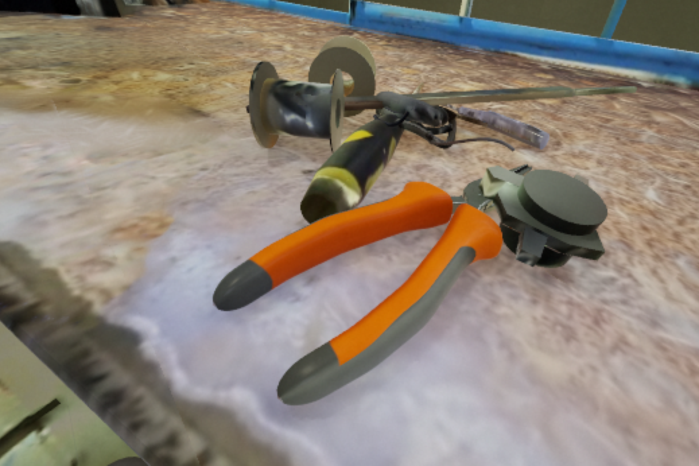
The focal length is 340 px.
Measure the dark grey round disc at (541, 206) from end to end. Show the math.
Real span ~ 4.5 cm
Edges: (537, 266), (545, 169)
Apparent span = sqrt((545 - 537)**2 + (266 - 169)**2) = 97 px
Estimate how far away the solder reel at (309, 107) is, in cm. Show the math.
Real span ~ 5.9 cm
Edges: (249, 103), (343, 110)
Apparent span = sqrt((343 - 249)**2 + (110 - 103)**2) = 94 px
Distance from the camera = focal length * real span / apparent span = 340 * 5.9 / 94 = 21.3 cm
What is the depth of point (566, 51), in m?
0.504
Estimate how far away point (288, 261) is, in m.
0.128
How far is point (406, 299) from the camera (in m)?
0.112
